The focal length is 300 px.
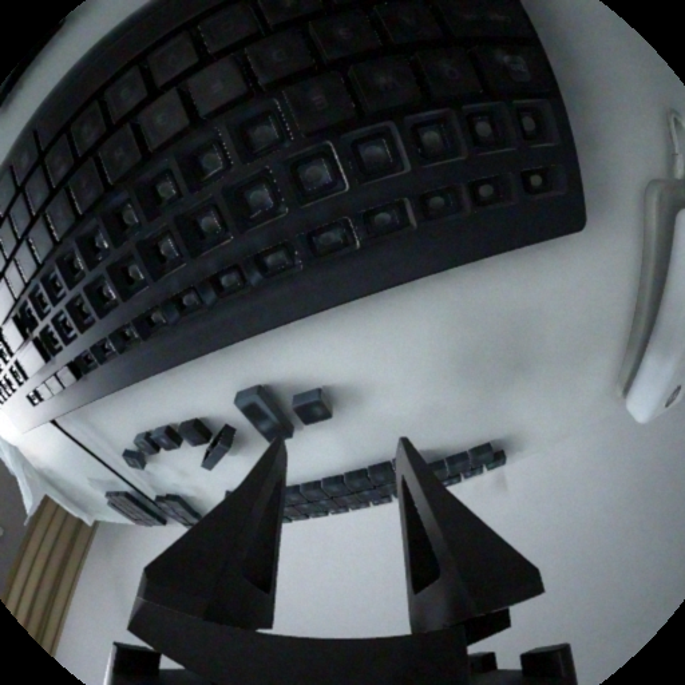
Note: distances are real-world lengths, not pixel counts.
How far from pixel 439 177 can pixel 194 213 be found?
7.7cm

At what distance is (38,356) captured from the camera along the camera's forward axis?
0.10 m

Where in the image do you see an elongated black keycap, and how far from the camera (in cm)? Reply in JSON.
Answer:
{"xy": [256, 396], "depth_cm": 13.3}

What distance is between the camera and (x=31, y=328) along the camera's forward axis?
98 mm

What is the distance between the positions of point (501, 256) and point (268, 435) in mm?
142

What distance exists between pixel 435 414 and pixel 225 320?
0.393ft

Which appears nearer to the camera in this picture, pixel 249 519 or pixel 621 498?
pixel 249 519

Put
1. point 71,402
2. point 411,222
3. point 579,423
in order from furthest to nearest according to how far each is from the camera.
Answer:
1. point 579,423
2. point 71,402
3. point 411,222

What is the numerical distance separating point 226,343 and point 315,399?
51 millimetres

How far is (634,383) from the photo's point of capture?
5.27 inches

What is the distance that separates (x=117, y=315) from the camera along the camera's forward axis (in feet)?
0.31

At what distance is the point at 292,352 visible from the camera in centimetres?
13.1

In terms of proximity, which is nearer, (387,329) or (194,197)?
(194,197)

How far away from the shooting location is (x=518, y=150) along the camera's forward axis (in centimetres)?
6.7

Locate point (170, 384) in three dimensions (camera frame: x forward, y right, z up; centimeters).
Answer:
(14.1, -9.3, -2.3)

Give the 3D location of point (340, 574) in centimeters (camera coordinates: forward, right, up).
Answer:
(78.4, -0.7, -78.6)

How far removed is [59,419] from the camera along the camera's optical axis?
163 millimetres

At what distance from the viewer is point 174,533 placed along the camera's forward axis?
1.14m
